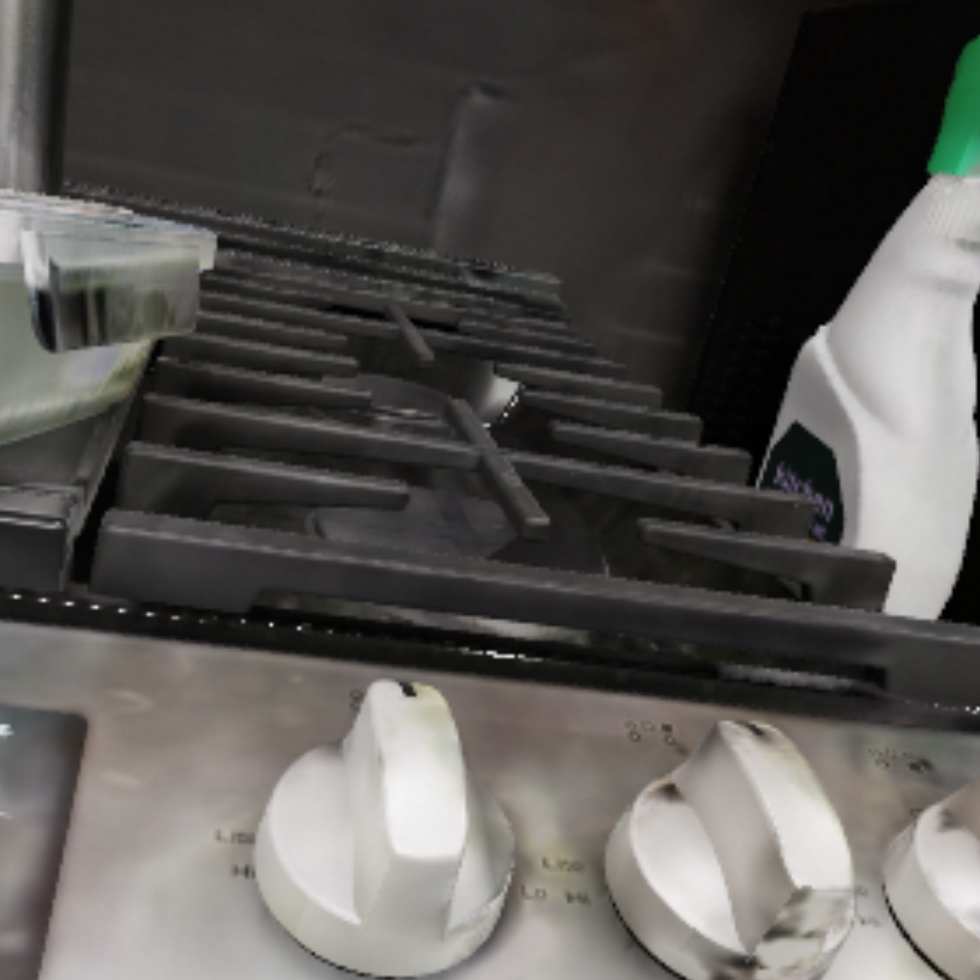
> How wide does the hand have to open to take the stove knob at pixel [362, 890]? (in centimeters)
5.1
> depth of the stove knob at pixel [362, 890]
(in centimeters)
20.2
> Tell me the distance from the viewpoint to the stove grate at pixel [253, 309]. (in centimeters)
59.4
